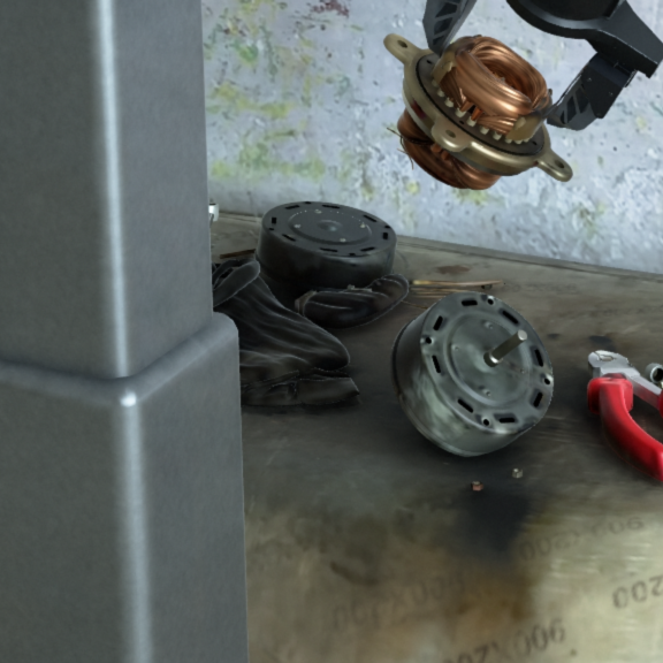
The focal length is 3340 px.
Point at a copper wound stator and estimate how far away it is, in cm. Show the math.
Pixel: (448, 104)
Endpoints: (475, 35), (481, 189)
Span in the image = sqrt((481 - 475)^2 + (189 - 35)^2) = 154 px
Physical span: about 9.5 cm
Depth = focal length * physical span / span in the image = 3340 * 9.5 / 154 = 206.0 cm
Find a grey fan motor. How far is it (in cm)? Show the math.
Pixel: (441, 385)
Endpoints: (426, 310), (516, 438)
Span in the image = sqrt((516 - 426)^2 + (438 - 310)^2) = 156 px
Physical span: about 9.0 cm
Depth = focal length * physical span / span in the image = 3340 * 9.0 / 156 = 192.7 cm
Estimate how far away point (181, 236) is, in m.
1.70
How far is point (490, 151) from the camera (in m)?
1.99
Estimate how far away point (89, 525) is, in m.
1.70
